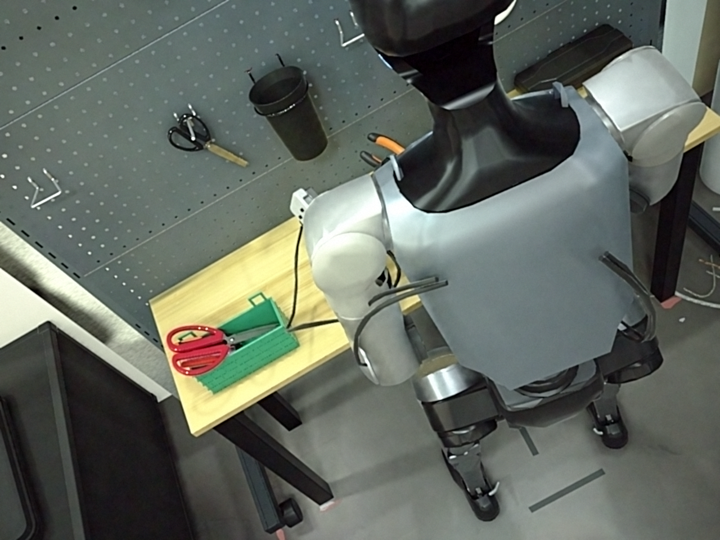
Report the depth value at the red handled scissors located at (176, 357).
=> Around 986 millimetres
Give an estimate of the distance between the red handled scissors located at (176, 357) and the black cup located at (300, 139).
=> Around 371 millimetres
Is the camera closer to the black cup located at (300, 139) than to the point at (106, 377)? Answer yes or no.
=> Yes
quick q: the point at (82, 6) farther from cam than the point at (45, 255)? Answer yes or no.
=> No
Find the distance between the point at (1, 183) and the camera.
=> Around 931 millimetres
